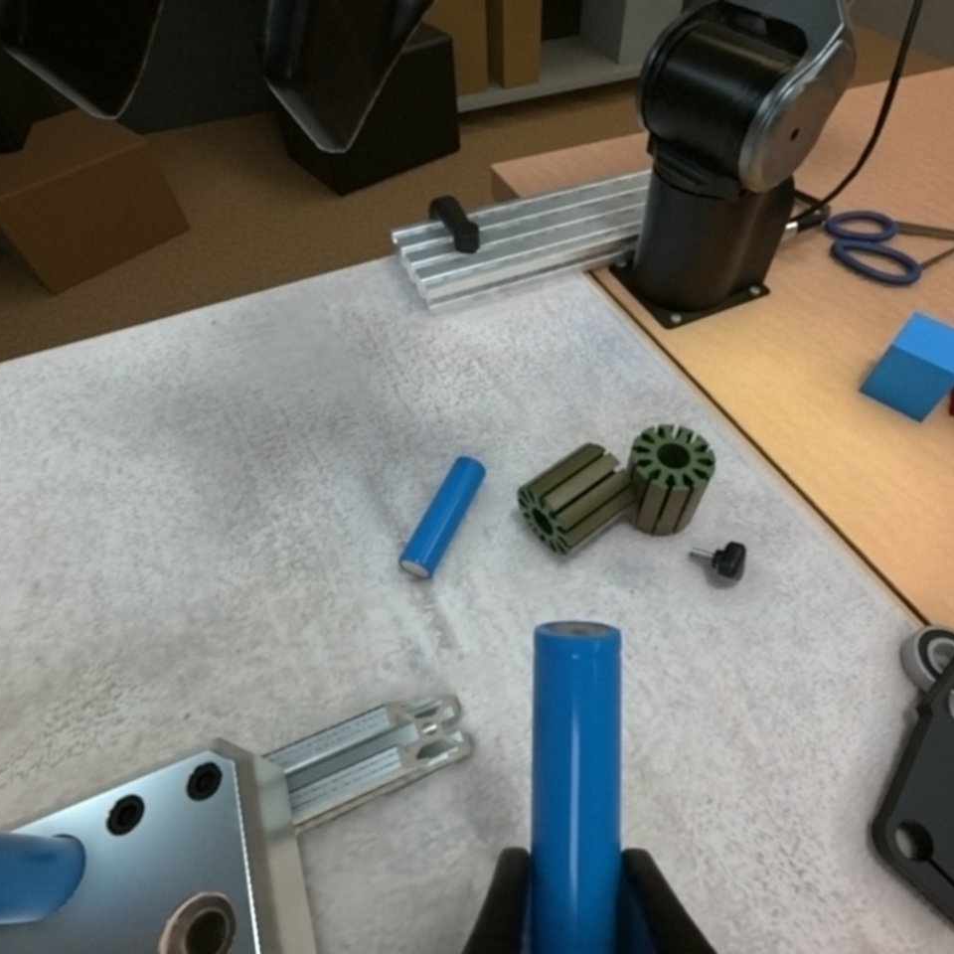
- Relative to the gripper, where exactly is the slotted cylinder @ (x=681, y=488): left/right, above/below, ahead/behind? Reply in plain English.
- Your fingertips get to the slotted cylinder @ (x=681, y=488) if you move the hand 61 mm right, 66 mm up and 149 mm forward.
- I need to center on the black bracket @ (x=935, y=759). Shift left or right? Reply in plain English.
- With the gripper as reference, the black bracket @ (x=935, y=759) sits to the right.
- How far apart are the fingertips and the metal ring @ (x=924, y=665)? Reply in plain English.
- Straight-line range from the fingertips to the metal ring @ (x=924, y=665): 208 mm.
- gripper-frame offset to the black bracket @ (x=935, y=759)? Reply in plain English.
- In the gripper's own frame, the offset from the fingertips to the black bracket @ (x=935, y=759) is 148 mm right, 33 mm down and 98 mm forward.
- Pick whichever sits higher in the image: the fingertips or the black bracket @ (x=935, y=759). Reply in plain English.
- In the image, the black bracket @ (x=935, y=759) appears higher than the fingertips.
